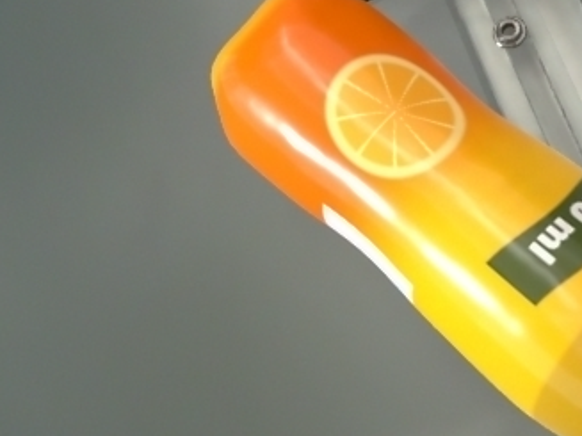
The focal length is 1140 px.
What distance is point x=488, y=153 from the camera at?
about 31.6 cm
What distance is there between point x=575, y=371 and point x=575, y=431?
about 2.0 cm
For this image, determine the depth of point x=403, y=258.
about 32.4 cm
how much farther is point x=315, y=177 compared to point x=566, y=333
about 4.6 cm
